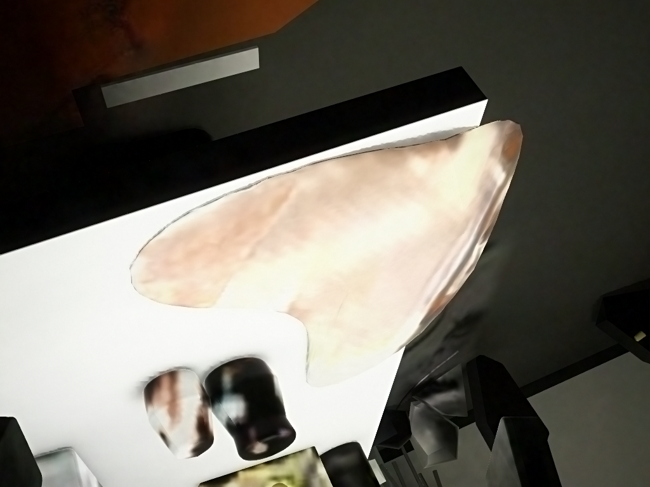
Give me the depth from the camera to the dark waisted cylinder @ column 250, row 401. ~491 mm
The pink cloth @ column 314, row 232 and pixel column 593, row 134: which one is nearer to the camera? the pink cloth @ column 314, row 232
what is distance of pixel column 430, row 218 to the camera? ~447 mm
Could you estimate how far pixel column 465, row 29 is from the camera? ~1328 mm
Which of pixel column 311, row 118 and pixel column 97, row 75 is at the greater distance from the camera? pixel column 97, row 75
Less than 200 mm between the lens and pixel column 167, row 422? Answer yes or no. no
